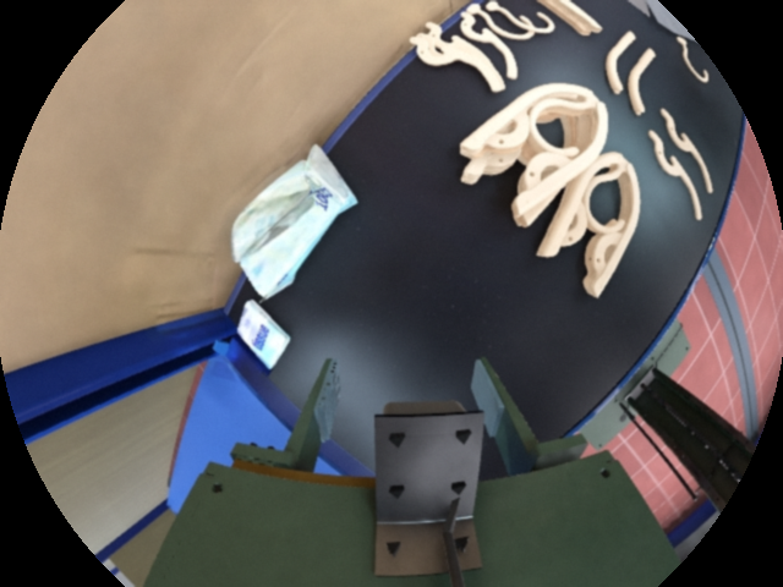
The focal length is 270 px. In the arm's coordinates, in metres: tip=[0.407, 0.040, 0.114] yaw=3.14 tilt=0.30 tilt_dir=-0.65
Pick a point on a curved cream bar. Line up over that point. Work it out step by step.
Curved cream bar: at (636, 108)
Spot straight below the gripper: (424, 335)
Offset right in the image ≈ 0.232 m
Offset up in the image ≈ 0.241 m
Image right, in the arm's axes = (cos(yaw), sin(yaw)) = (cos(3.14), sin(3.14)) = (-1.000, 0.002)
Image up, in the arm's axes = (-sin(yaw), cos(yaw)) = (-0.002, -1.000)
Move = offset right × image right + offset up × image up = 0.232 × (-1.000, 0.002) + 0.241 × (-0.002, -1.000) = (-0.232, -0.241) m
New position = tip + move = (0.407, 0.040) + (-0.232, -0.241) = (0.175, -0.201) m
Distance to move = √((-0.232)² + (-0.241)²) = 0.335 m
Lined up to begin with (within 0.02 m)? 0.335 ≥ 0.02, so no
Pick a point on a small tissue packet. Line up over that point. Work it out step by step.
Small tissue packet: at (263, 336)
Spot straight below the gripper: (424, 335)
Offset right in the image ≈ -0.167 m
Offset up in the image ≈ -0.010 m
Image right, in the arm's axes = (cos(yaw), sin(yaw)) = (cos(3.14), sin(3.14)) = (-1.000, 0.002)
Image up, in the arm's axes = (-sin(yaw), cos(yaw)) = (-0.002, -1.000)
Move = offset right × image right + offset up × image up = -0.167 × (-1.000, 0.002) + (-0.010) × (-0.002, -1.000) = (0.167, 0.010) m
New position = tip + move = (0.407, 0.040) + (0.167, 0.010) = (0.574, 0.050) m
Distance to move = √(0.167² + 0.010²) = 0.167 m
Lined up to begin with (within 0.02 m)? 0.167 ≥ 0.02, so no
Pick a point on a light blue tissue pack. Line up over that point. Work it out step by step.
Light blue tissue pack: at (304, 192)
Spot straight below the gripper: (424, 335)
Offset right in the image ≈ -0.096 m
Offset up in the image ≈ 0.129 m
Image right, in the arm's axes = (cos(yaw), sin(yaw)) = (cos(3.14), sin(3.14)) = (-1.000, 0.002)
Image up, in the arm's axes = (-sin(yaw), cos(yaw)) = (-0.002, -1.000)
Move = offset right × image right + offset up × image up = -0.096 × (-1.000, 0.002) + 0.129 × (-0.002, -1.000) = (0.096, -0.129) m
New position = tip + move = (0.407, 0.040) + (0.096, -0.129) = (0.503, -0.089) m
Distance to move = √(0.096² + (-0.129)²) = 0.161 m
Lined up to begin with (within 0.02 m)? 0.161 ≥ 0.02, so no
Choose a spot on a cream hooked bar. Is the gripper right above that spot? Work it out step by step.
Cream hooked bar: at (449, 51)
Spot straight below the gripper: (424, 335)
Offset right in the image ≈ 0.031 m
Offset up in the image ≈ 0.279 m
Image right, in the arm's axes = (cos(yaw), sin(yaw)) = (cos(3.14), sin(3.14)) = (-1.000, 0.002)
Image up, in the arm's axes = (-sin(yaw), cos(yaw)) = (-0.002, -1.000)
Move = offset right × image right + offset up × image up = 0.031 × (-1.000, 0.002) + 0.279 × (-0.002, -1.000) = (-0.032, -0.279) m
New position = tip + move = (0.407, 0.040) + (-0.032, -0.279) = (0.375, -0.239) m
Distance to move = √((-0.032)² + (-0.279)²) = 0.281 m
Lined up (within 0.02 m)? 0.281 ≥ 0.02, so no
